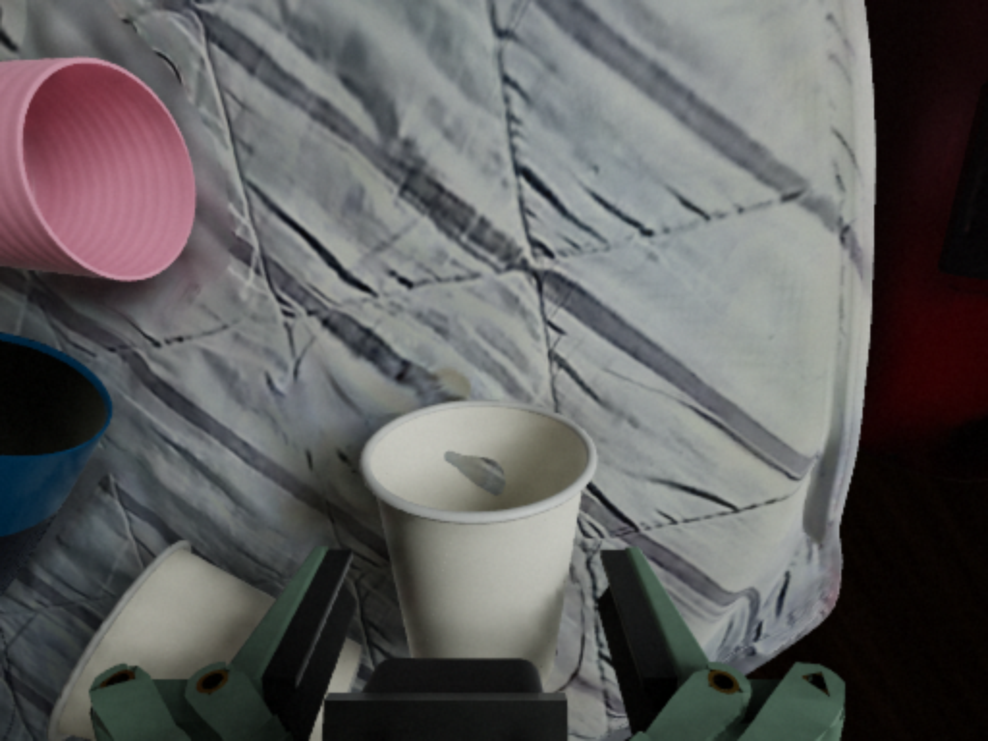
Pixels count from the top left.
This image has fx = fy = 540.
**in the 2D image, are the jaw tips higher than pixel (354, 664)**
yes

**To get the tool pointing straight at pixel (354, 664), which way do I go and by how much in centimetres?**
4.8 cm to the left; 5.6 cm down

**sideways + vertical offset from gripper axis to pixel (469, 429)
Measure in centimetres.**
0.4 cm to the left; 3.4 cm up

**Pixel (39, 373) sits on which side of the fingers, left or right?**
left

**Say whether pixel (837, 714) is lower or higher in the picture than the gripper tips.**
lower

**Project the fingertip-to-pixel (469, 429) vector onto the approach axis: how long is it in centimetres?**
2.6 cm

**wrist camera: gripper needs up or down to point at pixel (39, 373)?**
up

